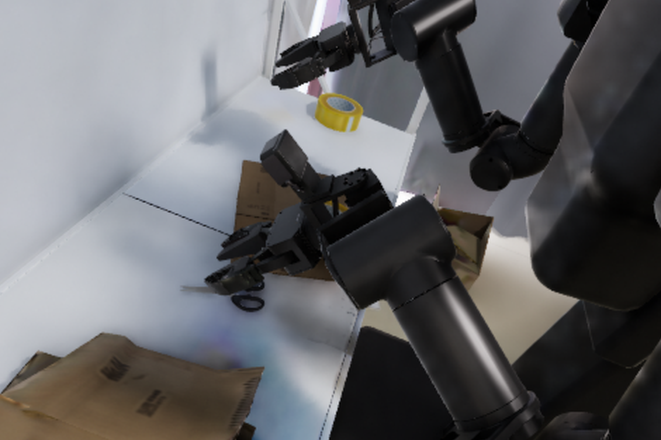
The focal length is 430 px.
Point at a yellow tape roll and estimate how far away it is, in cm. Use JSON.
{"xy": [334, 114], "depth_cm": 112.9}
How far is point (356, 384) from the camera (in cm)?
96.6
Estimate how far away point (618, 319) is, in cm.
46.4
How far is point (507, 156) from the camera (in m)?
0.708
